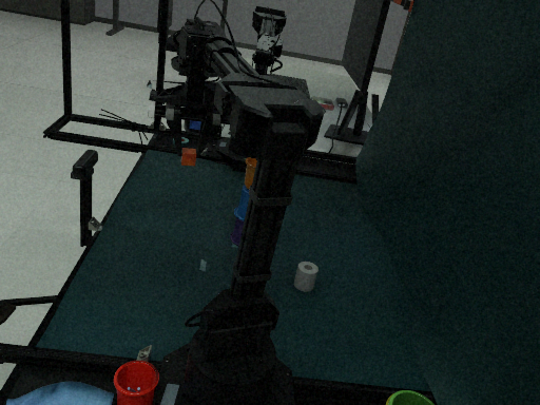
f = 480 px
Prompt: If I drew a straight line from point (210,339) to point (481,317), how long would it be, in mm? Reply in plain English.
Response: I'd say 466 mm.

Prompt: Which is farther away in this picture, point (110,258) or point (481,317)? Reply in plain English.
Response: I'd go with point (110,258).

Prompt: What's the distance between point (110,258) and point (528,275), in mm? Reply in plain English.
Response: Around 772 mm, point to point.

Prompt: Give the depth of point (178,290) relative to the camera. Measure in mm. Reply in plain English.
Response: About 946 mm from the camera.

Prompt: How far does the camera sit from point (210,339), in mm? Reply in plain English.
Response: Looks like 626 mm.

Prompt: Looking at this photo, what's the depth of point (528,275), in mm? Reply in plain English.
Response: I'd estimate 711 mm.

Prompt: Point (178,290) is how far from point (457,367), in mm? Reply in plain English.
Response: About 526 mm.

